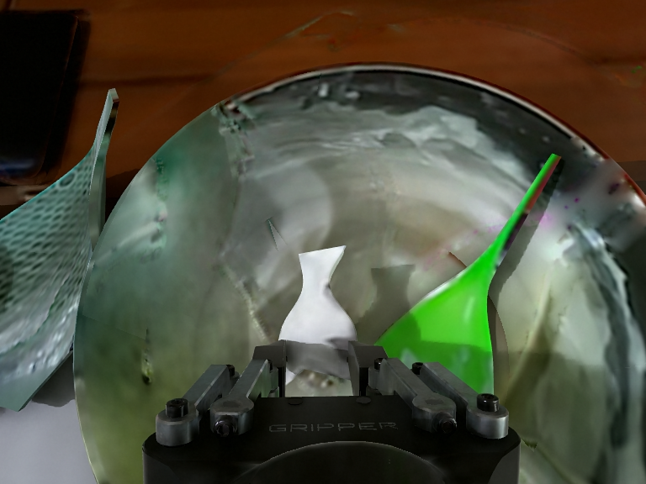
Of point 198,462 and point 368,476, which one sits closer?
point 368,476

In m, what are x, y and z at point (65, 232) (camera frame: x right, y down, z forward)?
(-0.165, -0.006, 0.303)

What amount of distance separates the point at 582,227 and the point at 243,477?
0.239 meters

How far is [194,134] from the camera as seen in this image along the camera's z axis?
250 mm

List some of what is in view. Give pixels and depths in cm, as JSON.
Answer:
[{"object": "green spatula", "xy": [464, 339], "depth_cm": 28.0}]

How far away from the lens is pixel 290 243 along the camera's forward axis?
1.014 feet

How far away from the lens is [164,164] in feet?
0.796

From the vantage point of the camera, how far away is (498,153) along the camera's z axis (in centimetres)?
28.3

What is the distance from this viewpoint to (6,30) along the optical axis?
391mm

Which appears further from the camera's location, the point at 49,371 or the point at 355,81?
the point at 355,81

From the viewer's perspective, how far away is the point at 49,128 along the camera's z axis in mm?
347

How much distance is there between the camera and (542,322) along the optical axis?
0.928ft

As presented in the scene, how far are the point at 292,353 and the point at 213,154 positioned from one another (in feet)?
0.391

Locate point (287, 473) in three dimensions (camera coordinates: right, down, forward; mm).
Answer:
(-6, 41, 85)

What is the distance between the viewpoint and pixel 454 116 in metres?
0.282

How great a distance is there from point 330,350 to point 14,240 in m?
0.221

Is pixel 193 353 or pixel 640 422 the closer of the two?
pixel 640 422

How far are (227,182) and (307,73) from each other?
7.8 centimetres
